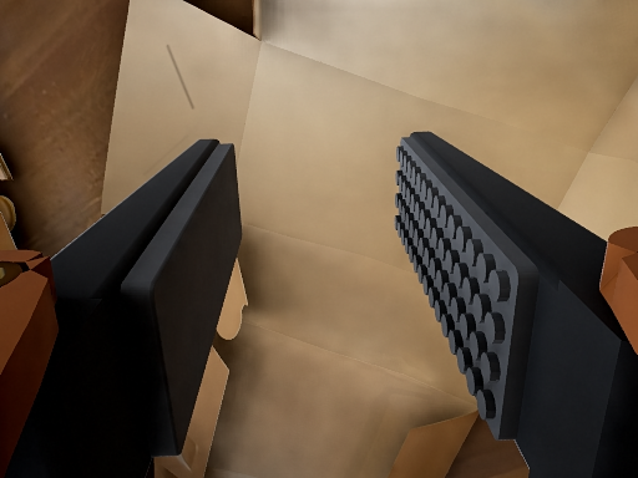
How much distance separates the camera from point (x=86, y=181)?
~21.3 cm

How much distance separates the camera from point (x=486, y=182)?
~7.2 cm

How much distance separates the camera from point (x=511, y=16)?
~16.0 cm

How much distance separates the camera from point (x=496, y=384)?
~5.6 cm

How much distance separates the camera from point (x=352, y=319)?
~21.4 cm

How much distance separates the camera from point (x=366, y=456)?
~23.7 cm

